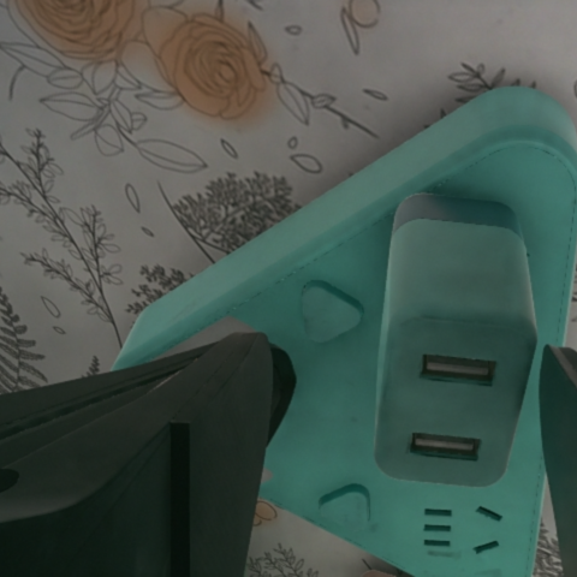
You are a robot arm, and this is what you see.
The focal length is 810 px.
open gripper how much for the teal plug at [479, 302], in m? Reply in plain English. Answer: The span of the teal plug at [479, 302] from edge to edge is 0.027 m.
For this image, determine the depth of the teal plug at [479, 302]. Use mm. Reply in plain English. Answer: The teal plug at [479, 302] appears at a camera distance of 137 mm.
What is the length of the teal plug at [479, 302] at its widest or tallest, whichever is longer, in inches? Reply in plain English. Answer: The longest side of the teal plug at [479, 302] is approximately 2.3 in.
